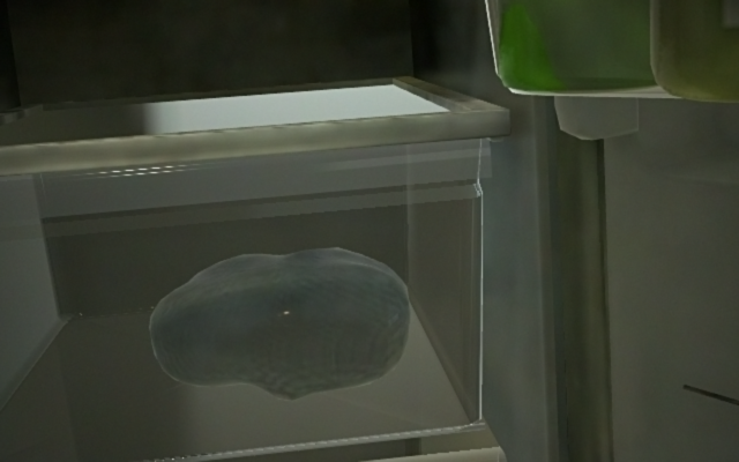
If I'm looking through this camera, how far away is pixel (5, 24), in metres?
1.056 metres.
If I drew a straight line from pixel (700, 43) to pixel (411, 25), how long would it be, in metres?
0.842 metres.
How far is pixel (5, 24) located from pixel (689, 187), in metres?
0.825 metres.
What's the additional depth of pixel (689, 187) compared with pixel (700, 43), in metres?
0.165 metres.
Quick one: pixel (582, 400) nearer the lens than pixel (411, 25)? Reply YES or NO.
YES.
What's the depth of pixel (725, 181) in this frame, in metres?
0.433 metres.
